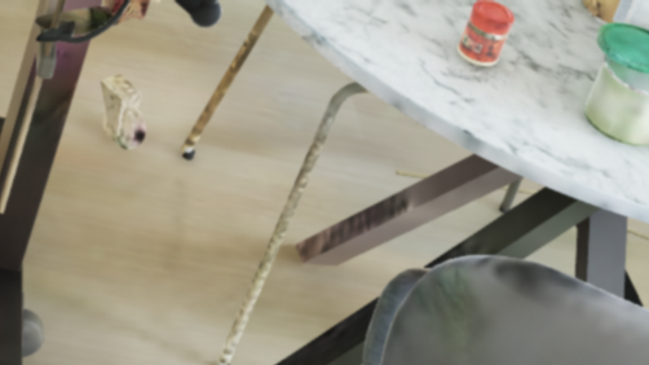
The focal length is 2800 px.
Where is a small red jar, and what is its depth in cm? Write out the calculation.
Position in the image: (473, 40)
Endpoints: (461, 37), (501, 52)
Span in pixels = sqrt((501 - 461)^2 + (52 - 37)^2) = 43 px
Actual span ≈ 4.3 cm
Depth = focal length * actual span / span in pixels = 2800 * 4.3 / 43 = 280.0 cm
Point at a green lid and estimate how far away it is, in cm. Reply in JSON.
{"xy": [626, 36], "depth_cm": 283.0}
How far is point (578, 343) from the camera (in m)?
2.480
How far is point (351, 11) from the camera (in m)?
2.851
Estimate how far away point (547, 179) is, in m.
2.717
